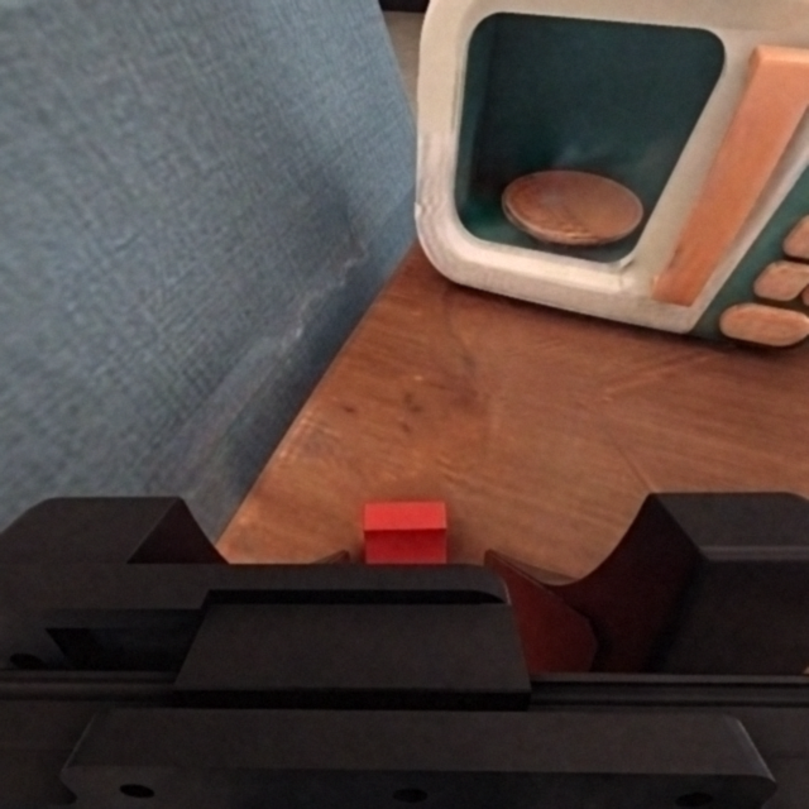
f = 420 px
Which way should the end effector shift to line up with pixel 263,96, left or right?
left
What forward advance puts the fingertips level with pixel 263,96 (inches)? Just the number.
8.3
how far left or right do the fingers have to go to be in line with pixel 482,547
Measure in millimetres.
right by 26
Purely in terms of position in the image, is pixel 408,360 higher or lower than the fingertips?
higher
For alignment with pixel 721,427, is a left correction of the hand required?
nope
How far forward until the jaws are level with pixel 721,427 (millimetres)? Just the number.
60
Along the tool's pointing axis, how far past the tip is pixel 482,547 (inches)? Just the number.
0.3
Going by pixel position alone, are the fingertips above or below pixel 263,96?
below
